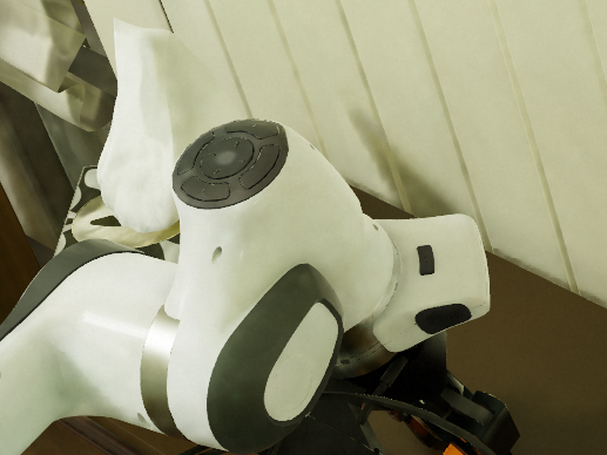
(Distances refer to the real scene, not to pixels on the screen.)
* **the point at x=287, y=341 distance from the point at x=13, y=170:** 3.6 feet
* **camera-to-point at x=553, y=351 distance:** 5.5 feet
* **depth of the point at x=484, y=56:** 5.4 feet
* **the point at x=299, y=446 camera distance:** 4.8 feet
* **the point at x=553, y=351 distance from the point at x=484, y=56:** 0.7 feet
